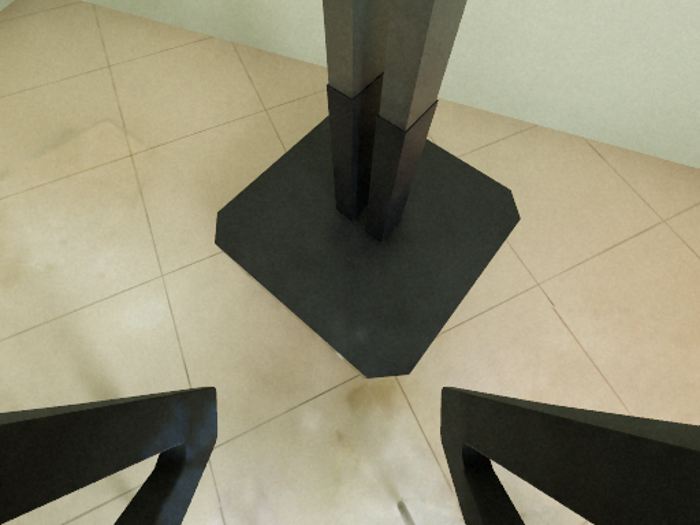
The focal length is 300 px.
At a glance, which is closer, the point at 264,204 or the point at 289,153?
the point at 264,204

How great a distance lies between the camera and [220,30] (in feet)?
4.45

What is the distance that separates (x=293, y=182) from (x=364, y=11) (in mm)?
491

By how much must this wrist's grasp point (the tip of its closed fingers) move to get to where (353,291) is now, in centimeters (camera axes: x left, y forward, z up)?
(-1.3, 60.9, -2.9)

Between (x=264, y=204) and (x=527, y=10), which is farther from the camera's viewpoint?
(x=527, y=10)

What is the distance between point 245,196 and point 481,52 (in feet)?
3.16

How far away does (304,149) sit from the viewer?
0.84 m

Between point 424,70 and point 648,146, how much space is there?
1.31 metres

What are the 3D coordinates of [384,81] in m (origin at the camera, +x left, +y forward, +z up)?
(-0.043, 0.367, 0.223)

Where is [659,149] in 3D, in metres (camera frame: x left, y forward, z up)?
(-1.154, 1.113, 0.420)

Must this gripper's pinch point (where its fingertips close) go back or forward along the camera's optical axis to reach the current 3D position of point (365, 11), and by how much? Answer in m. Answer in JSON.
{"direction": "forward", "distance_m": 0.265}

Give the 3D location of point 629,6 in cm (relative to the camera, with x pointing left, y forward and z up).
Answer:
(-76.3, 81.5, 69.9)

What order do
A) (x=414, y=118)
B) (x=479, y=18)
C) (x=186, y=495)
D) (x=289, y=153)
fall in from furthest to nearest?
1. (x=479, y=18)
2. (x=289, y=153)
3. (x=414, y=118)
4. (x=186, y=495)

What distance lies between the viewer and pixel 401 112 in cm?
38.7

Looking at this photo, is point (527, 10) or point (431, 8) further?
point (527, 10)

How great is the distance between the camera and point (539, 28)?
927mm

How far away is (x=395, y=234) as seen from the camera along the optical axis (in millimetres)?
740

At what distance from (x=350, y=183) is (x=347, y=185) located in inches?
0.53

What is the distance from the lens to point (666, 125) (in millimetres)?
1033

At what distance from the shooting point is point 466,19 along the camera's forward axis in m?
0.98

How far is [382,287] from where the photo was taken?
2.263 feet

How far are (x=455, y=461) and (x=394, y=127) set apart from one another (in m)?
0.42

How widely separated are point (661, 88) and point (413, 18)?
1.18 meters

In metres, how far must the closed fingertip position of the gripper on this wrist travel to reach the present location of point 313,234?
0.68

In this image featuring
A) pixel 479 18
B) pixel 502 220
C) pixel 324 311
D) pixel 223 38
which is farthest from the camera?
pixel 223 38

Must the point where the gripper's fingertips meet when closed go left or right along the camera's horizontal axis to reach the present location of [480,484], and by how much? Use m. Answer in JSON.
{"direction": "right", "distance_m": 0.031}

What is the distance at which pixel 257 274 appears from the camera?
702mm
